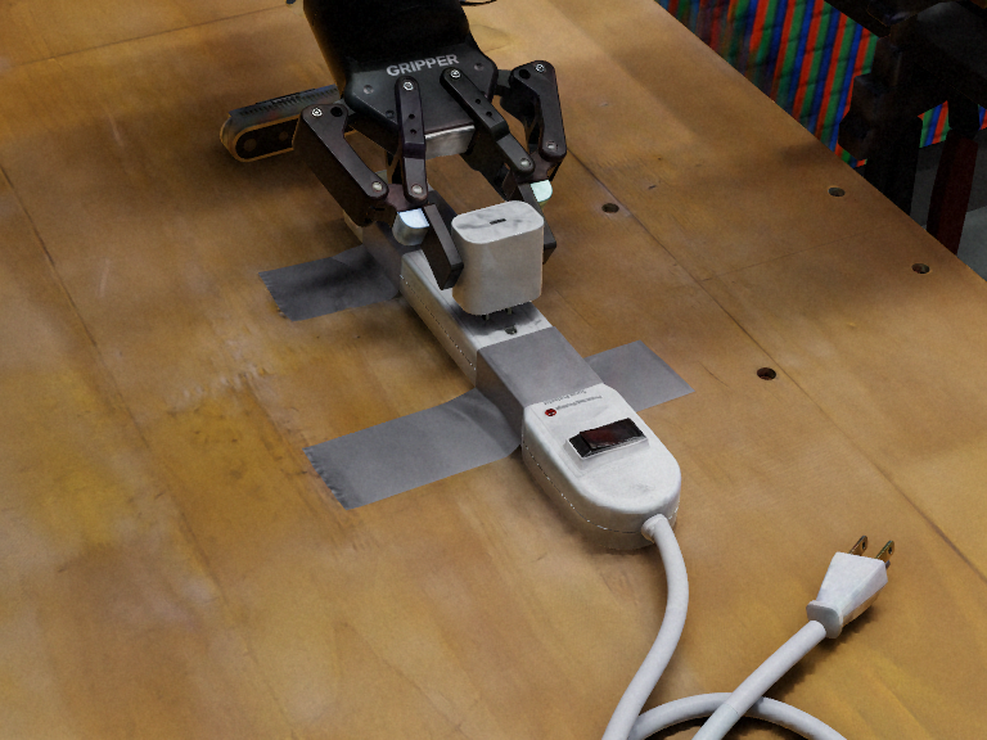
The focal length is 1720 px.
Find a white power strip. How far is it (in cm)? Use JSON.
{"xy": [649, 474], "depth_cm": 76.0}
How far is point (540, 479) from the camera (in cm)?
78.8
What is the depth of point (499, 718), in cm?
68.9
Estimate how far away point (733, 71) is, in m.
1.089
